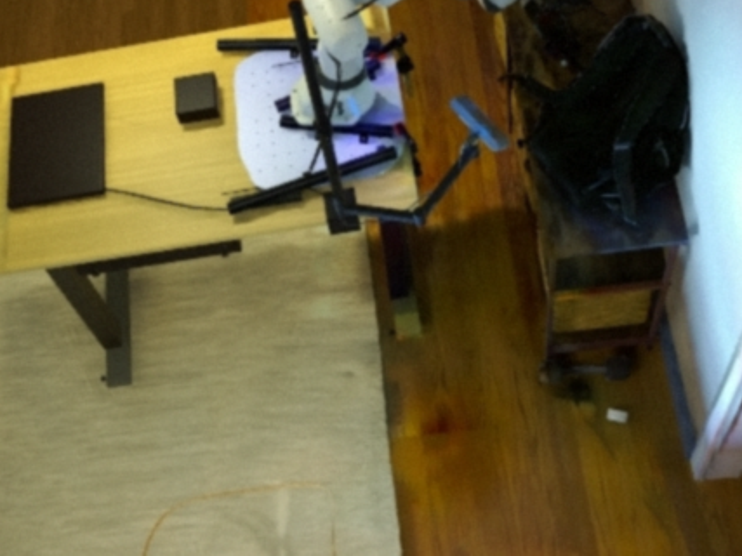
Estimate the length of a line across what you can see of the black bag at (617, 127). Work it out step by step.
Actual size ≈ 42.3 cm
Edges: (538, 166), (687, 93)
Size in the image = sqrt((687 - 538)^2 + (166 - 93)^2) = 166 px
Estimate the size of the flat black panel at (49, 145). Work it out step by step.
Actual size ≈ 27.4 cm
Edges: (9, 147), (104, 144)
Size in the image = sqrt((104 - 9)^2 + (147 - 144)^2) = 95 px
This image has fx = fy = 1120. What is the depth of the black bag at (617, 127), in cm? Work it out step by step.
Depth = focal length * actual size / size in the image = 1120 * 42.3 / 166 = 285.4 cm
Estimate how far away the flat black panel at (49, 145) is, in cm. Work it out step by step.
Depth = focal length * actual size / size in the image = 1120 * 27.4 / 95 = 323.0 cm
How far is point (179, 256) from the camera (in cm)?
316.8
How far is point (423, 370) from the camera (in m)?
3.573
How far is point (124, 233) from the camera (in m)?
2.920
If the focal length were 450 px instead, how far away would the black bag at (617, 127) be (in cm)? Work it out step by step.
Depth = focal length * actual size / size in the image = 450 * 42.3 / 166 = 114.7 cm
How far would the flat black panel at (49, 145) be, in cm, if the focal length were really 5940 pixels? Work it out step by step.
Depth = focal length * actual size / size in the image = 5940 * 27.4 / 95 = 1713.2 cm
